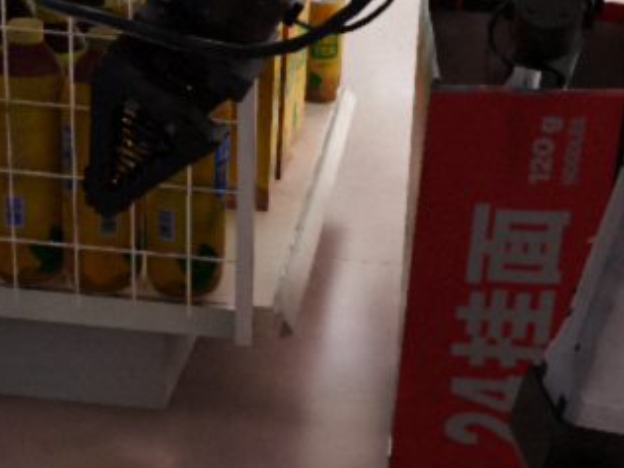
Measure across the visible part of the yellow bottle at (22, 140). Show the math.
True size ≈ 6.1 cm
Edge pixels: (19, 169), (26, 104)
Apparent size = √((26 − 19)² + (169 − 104)²) = 65 px
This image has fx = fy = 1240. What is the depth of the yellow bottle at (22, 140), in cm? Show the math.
Depth = focal length × true size ÷ apparent size = 1240 × 6.1 ÷ 65 = 116.4 cm
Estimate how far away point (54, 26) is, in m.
1.163
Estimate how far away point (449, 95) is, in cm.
92.7
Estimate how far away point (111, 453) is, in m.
1.133
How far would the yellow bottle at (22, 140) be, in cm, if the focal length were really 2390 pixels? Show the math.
Depth = focal length × true size ÷ apparent size = 2390 × 6.1 ÷ 65 = 224.3 cm
